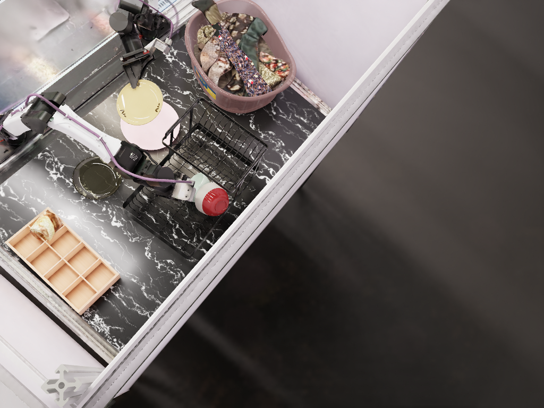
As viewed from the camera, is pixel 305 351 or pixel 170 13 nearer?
pixel 170 13

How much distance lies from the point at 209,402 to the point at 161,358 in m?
0.293

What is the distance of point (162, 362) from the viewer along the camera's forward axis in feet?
7.194

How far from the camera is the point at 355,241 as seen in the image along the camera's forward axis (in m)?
2.586

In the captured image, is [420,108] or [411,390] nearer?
[411,390]

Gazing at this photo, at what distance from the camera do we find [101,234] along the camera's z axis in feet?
5.152

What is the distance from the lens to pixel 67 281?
1497 millimetres

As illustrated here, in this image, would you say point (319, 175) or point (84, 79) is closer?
point (84, 79)

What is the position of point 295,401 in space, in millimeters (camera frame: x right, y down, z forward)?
(110, 915, 2260)

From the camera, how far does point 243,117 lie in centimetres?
181.9

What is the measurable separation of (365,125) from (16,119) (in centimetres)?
195.0

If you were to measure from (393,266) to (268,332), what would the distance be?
764mm

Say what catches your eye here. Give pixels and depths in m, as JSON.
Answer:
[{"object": "dark green tie", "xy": [257, 24], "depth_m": 1.815}, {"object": "light wooden compartment box", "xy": [70, 275], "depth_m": 1.505}, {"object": "black dish rack", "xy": [244, 159], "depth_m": 1.691}, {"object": "yellow plate", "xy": [146, 109], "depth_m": 1.562}, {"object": "translucent pink plastic tub", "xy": [226, 103], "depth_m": 1.740}, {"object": "dark patterned tie", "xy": [221, 36], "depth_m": 1.768}]

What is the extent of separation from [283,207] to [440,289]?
946 millimetres

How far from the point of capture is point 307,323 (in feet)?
7.837

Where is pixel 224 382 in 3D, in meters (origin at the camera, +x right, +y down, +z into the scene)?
(-0.217, 0.814, 2.220)

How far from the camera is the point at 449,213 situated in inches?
108.94

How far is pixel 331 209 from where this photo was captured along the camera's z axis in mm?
2618
